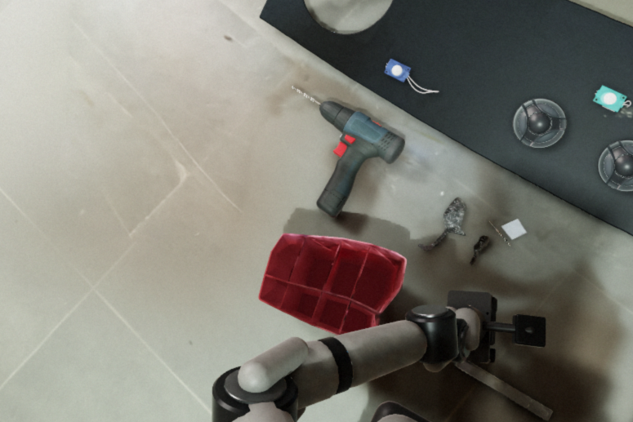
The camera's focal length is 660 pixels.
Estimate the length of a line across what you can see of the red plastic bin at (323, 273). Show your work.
Physical size ≈ 20.4 cm
Edges: (267, 264), (391, 300)
Apparent size = √((391 − 267)² + (300 − 264)²) = 129 px
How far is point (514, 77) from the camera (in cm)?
113.3
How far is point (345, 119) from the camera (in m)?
1.19
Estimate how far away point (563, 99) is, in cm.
110.6
